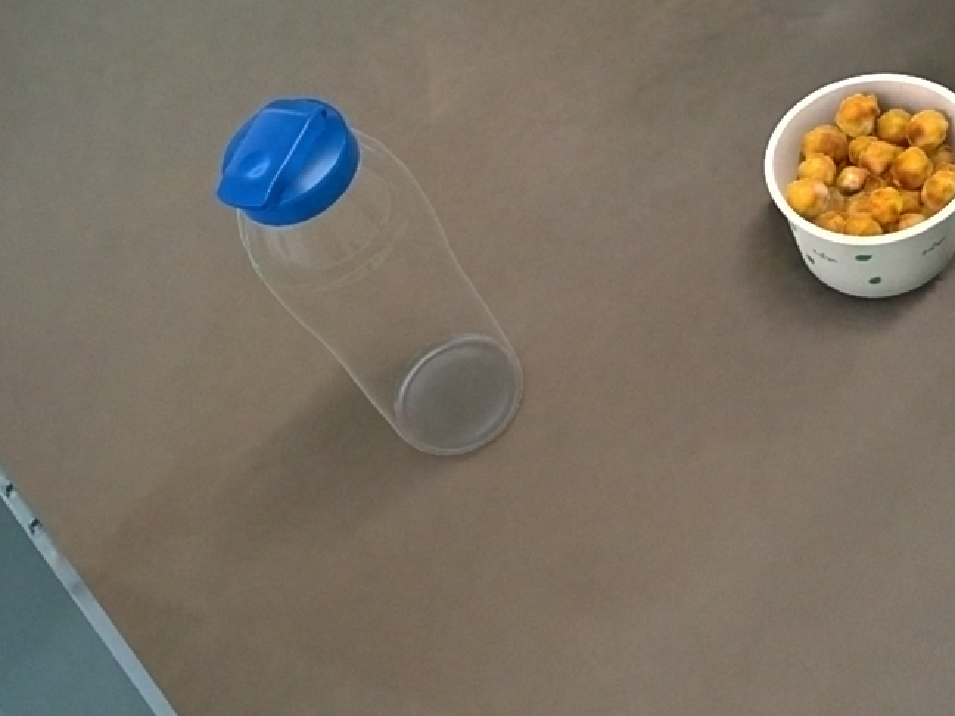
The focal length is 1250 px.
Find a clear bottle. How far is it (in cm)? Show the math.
Position in the image: (394, 323)
Endpoints: (328, 349), (456, 259)
Span in pixels = sqrt((456 - 328)^2 + (349 - 259)^2) = 156 px
Actual span ≈ 8.1 cm
Distance = focal length * actual span / span in pixels = 1250 * 8.1 / 156 = 64.9 cm
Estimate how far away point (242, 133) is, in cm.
57.6
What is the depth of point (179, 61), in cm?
99.7
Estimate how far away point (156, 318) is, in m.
0.874
